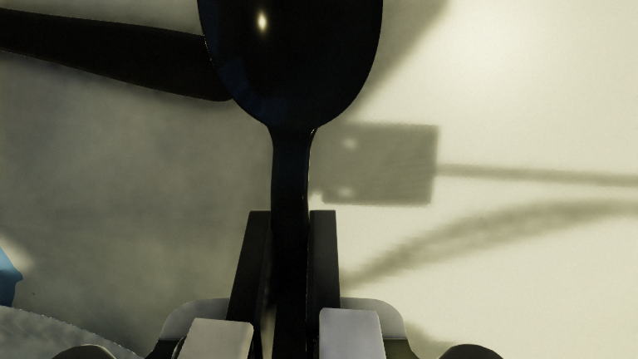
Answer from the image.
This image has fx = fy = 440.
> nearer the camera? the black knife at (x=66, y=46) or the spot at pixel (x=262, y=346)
The spot at pixel (x=262, y=346).
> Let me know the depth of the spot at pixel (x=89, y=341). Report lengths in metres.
0.17 m.
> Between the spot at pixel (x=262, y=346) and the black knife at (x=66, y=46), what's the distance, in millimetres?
108 mm.
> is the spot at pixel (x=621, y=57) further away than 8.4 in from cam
No.
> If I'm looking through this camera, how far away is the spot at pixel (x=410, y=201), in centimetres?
15 cm.
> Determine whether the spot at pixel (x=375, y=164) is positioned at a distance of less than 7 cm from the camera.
No.
